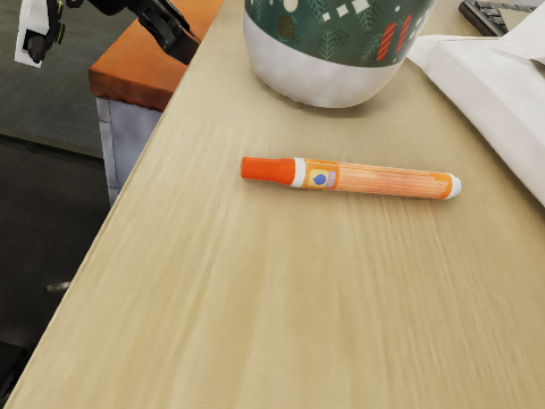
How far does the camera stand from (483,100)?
0.28 meters

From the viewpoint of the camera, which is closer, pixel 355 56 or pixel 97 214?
pixel 355 56

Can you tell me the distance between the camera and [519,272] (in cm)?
21.0

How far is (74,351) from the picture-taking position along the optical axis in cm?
13.1

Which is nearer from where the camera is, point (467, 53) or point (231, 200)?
point (231, 200)

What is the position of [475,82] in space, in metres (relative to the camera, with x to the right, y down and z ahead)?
(0.154, -0.093, 0.291)

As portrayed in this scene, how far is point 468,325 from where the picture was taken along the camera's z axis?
0.587ft

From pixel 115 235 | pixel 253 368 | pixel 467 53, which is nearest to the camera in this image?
pixel 253 368

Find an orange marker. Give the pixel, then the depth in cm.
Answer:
(443, 182), 22.3 cm

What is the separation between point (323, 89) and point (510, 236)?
0.469ft

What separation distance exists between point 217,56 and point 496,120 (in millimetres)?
209

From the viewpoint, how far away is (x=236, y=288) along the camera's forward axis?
162mm

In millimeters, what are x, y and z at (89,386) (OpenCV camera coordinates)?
(-62, 62, 125)

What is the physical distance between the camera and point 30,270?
0.86 meters

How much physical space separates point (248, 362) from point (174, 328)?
0.103ft

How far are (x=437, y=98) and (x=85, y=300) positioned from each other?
308 mm

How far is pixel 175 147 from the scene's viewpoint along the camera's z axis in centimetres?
21.1

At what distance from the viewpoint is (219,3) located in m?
0.73
